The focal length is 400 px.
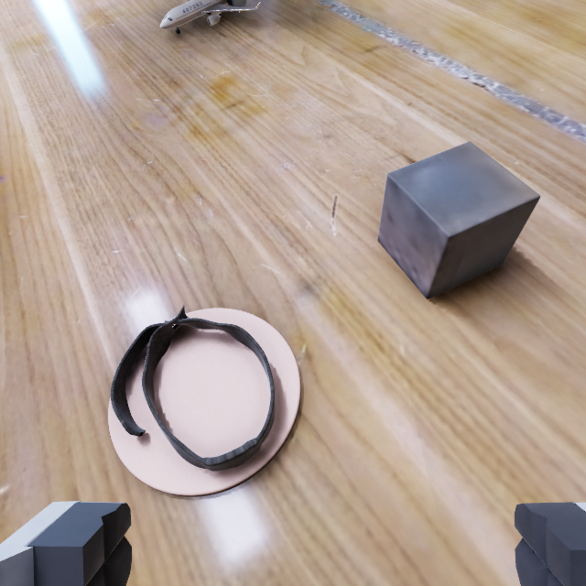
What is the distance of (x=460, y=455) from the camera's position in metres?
0.182

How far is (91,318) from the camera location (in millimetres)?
240

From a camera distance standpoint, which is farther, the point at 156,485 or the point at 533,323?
the point at 533,323

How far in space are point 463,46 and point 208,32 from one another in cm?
27.2

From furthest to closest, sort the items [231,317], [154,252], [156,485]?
[154,252] > [231,317] > [156,485]

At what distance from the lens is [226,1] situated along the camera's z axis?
0.467 m

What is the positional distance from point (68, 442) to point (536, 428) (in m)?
0.224

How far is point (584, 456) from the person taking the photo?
0.585ft

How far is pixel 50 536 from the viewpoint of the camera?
0.069 m

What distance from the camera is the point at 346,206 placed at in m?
0.278

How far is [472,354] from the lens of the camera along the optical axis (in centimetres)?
20.9

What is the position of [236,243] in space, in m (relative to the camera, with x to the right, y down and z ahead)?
(-0.037, -0.033, 0.266)

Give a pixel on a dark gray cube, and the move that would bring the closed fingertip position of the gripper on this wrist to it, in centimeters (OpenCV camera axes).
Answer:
(433,232), offset (6.3, -7.9, 11.3)

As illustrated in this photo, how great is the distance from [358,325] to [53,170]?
0.277 m

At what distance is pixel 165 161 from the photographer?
32.2 cm

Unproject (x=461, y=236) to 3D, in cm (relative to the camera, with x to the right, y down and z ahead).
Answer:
(8.0, -2.7, 19.1)

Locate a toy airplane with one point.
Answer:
(199, 7)

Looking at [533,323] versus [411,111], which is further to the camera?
[411,111]

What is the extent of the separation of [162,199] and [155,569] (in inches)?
8.98
